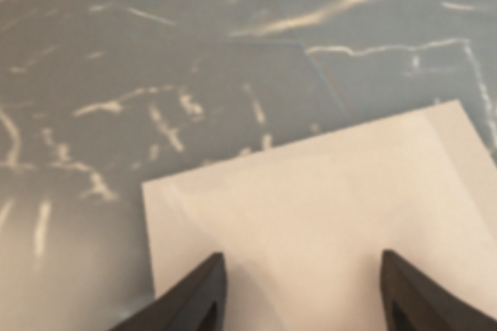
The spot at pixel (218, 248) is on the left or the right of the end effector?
Left
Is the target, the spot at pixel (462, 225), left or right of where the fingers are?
Right
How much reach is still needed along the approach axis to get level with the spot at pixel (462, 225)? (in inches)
0.5 in
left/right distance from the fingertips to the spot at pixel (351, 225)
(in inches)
Right by 0.7 in
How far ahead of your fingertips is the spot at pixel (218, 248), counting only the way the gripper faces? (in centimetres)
0.8 cm
